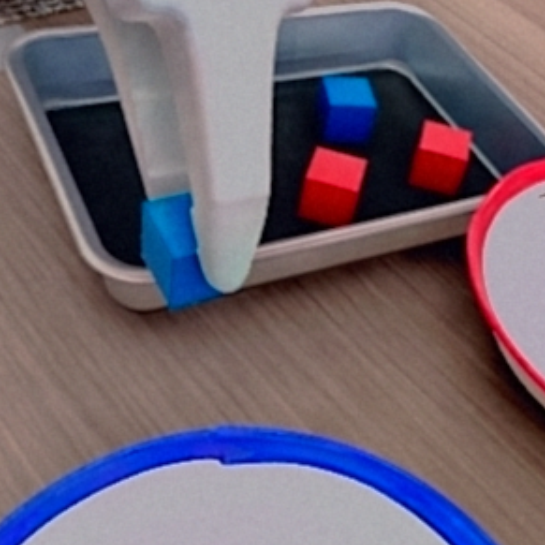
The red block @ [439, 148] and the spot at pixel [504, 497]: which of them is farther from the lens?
the red block @ [439, 148]

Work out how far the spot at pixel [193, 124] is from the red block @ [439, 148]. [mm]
roughly 166 millimetres

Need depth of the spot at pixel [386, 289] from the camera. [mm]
roughly 289 millimetres

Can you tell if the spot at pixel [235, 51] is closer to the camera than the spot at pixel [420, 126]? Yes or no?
yes

